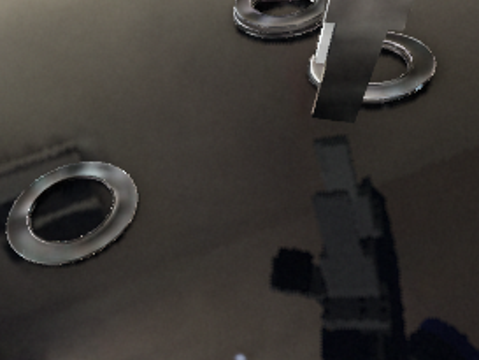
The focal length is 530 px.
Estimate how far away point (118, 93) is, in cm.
32.6
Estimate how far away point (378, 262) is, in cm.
21.0
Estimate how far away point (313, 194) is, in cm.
24.1
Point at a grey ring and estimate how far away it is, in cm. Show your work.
Location: (125, 185)
Endpoints: (10, 243), (133, 182)
Size in the image = sqrt((133 - 10)**2 + (243 - 182)**2) = 137 px
True size ~ 6.6 cm
Depth = focal length * true size / size in the image = 530 * 6.6 / 137 = 25.5 cm
